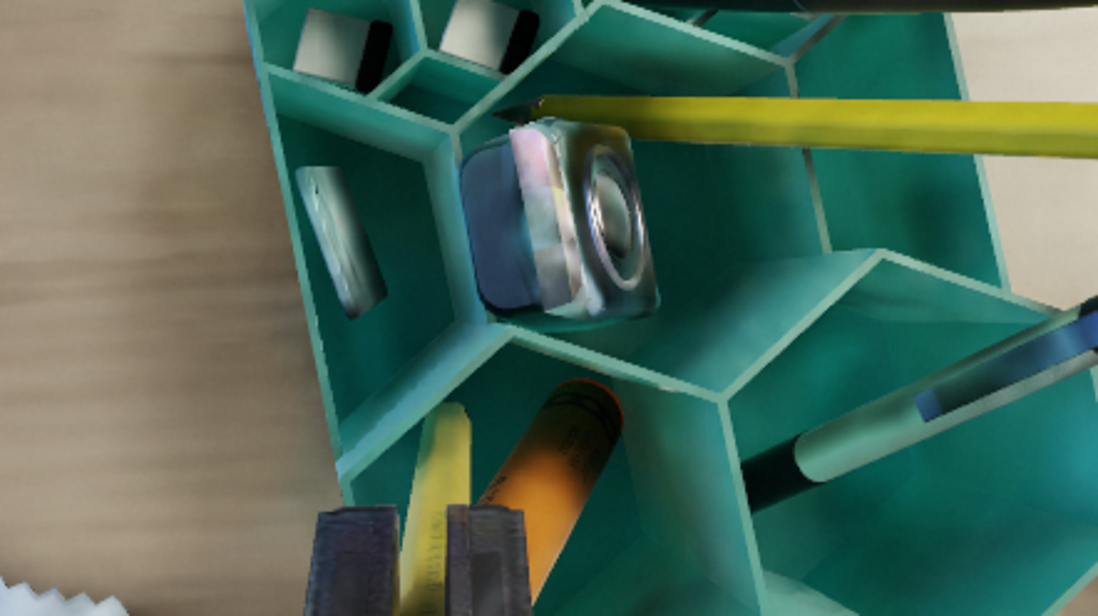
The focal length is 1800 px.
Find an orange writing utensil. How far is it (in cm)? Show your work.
Location: (577, 453)
Edges: (504, 462), (585, 503)
Size in the image = √((585 - 504)² + (503 - 462)²) = 91 px
Real size ≈ 1.4 cm
Distance = focal length × real size / size in the image = 1800 × 1.4 / 91 = 27.7 cm
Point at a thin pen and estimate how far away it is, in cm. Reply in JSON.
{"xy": [1069, 344], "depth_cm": 23.2}
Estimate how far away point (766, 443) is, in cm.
32.5
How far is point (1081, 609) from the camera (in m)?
0.330
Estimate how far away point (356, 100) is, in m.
0.262
